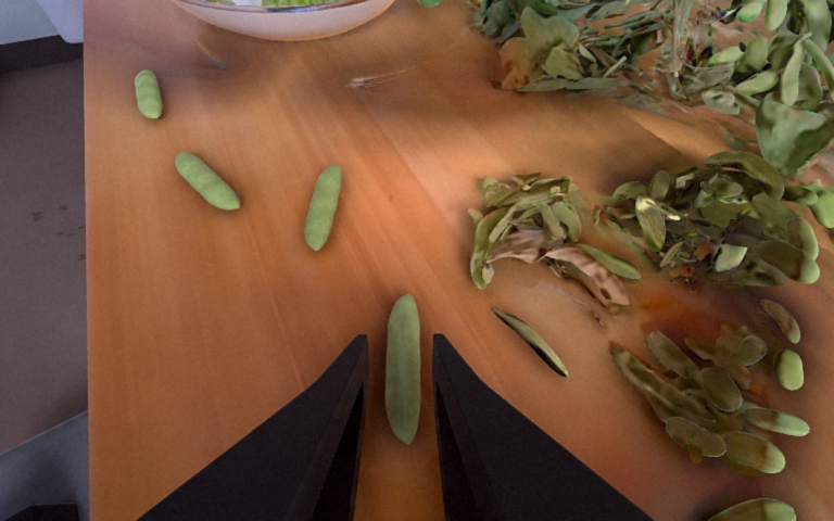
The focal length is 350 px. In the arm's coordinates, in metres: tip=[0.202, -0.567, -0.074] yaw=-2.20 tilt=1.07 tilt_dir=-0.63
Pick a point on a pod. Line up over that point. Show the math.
Pod: pixel (325, 208)
Going straight down, the gripper lands at: (401, 361)
Gap right in the picture ≈ -0.036 m
Gap up in the picture ≈ 0.073 m
Picture right, in the arm's axes = (cos(yaw), sin(yaw)) = (cos(-2.20), sin(-2.20)) = (-0.589, -0.808)
Picture up, in the arm's axes = (-sin(yaw), cos(yaw)) = (0.808, -0.589)
Move = gap right × picture right + gap up × picture up = -0.036 × (-0.589, -0.808) + 0.073 × (0.808, -0.589) = (0.080, -0.014) m
Goal = tip + move = (0.202, -0.567) + (0.080, -0.014) = (0.282, -0.581) m
Distance to move = √(0.080² + (-0.014)²) = 0.081 m
Lined up before the move (within 0.02 m)? 0.081 ≥ 0.02, so no
